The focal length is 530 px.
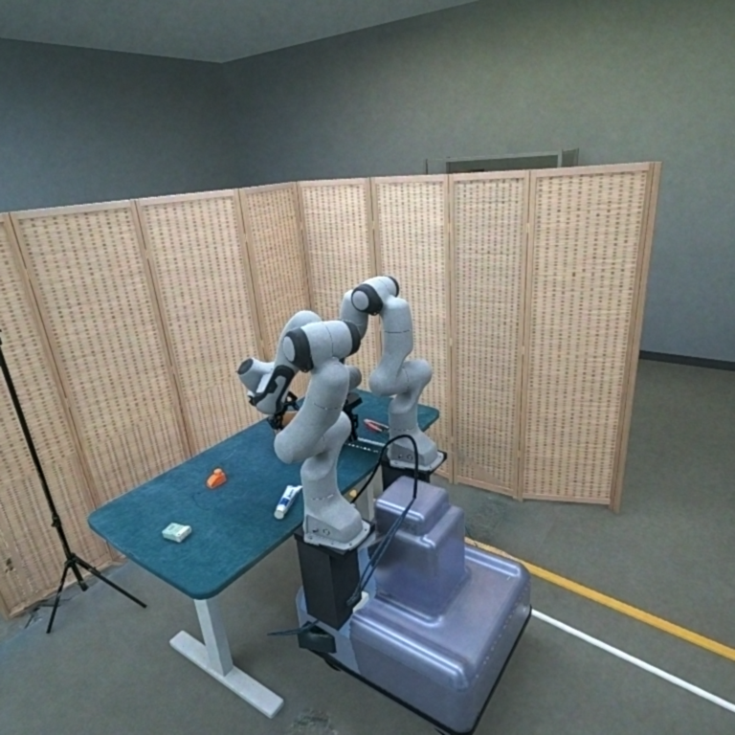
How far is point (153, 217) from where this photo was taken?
2521 millimetres

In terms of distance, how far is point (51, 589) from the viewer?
256.1 cm

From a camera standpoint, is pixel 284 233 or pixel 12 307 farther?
pixel 284 233

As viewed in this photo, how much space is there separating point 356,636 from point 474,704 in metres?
0.421

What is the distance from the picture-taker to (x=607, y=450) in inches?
108.11

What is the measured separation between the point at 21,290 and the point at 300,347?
5.140 feet

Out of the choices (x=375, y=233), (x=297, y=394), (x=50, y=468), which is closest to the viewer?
(x=50, y=468)

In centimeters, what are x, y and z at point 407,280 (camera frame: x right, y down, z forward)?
(22.0, -48.1, 293.9)

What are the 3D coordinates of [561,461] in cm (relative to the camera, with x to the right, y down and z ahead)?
(103.5, 50.3, 282.9)

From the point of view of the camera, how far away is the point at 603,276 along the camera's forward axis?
95.77 inches

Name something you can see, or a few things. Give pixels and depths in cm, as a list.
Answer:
- black tripod (71, 557): 237.6 cm

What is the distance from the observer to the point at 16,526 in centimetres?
239.8

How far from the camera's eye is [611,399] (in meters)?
2.641

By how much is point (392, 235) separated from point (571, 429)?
1401 mm

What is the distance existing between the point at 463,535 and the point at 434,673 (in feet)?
1.484

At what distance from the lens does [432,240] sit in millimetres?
2731

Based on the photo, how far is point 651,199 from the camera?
224.6 cm
